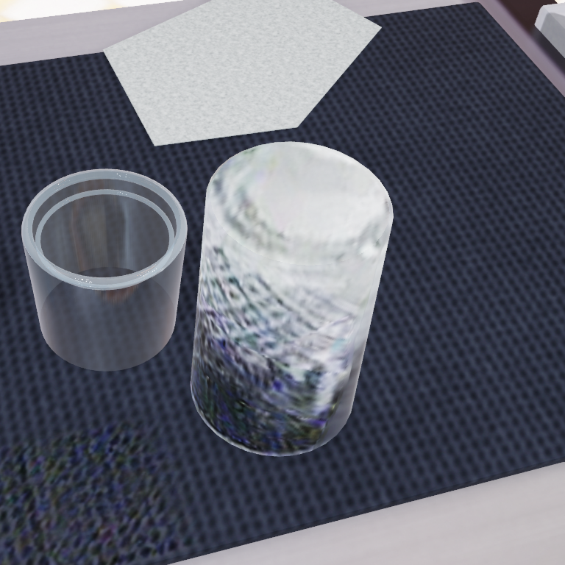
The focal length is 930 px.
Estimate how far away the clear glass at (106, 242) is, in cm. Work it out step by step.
Physical size ≈ 11.2 cm
Endpoints: (91, 170), (133, 367)
Apparent size = sqrt((133 - 91)^2 + (367 - 170)^2) = 201 px
Distance = focal length * physical size / apparent size = 930 * 11.2 / 201 = 51.8 cm
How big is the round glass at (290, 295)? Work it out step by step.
Physical size ≈ 16.4 cm
Endpoints: (276, 456), (305, 142)
Apparent size = sqrt((305 - 276)^2 + (456 - 142)^2) = 315 px
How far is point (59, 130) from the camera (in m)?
0.66
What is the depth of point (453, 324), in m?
0.56
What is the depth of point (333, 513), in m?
0.47
